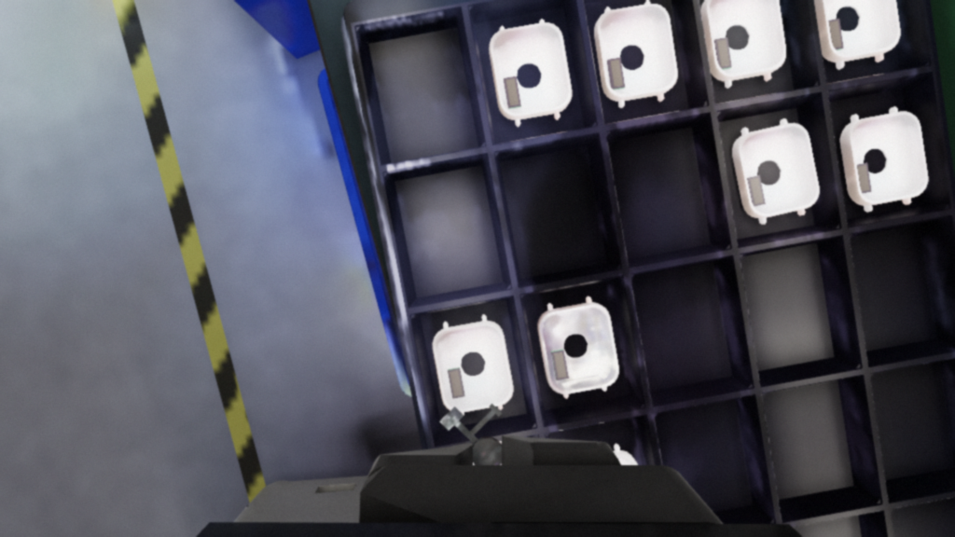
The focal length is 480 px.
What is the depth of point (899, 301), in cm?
26.2
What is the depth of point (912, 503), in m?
0.251
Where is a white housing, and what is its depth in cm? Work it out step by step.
Pixel: (580, 374)
Endpoints: (570, 305), (585, 390)
Apparent size = √((585 - 570)² + (390 - 305)²) = 86 px
Actual size ≈ 4.6 cm
Depth = focal length · actual size / apparent size = 480 · 4.6 / 86 = 25.7 cm
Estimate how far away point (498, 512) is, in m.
0.094
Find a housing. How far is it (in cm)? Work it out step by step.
Pixel: (643, 32)
Endpoints: (629, 7), (642, 97)
Apparent size = √((642 - 629)² + (97 - 7)²) = 91 px
Actual size ≈ 4.7 cm
Depth = focal length · actual size / apparent size = 480 · 4.7 / 91 = 24.8 cm
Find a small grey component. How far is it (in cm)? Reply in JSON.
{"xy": [490, 451], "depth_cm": 17.9}
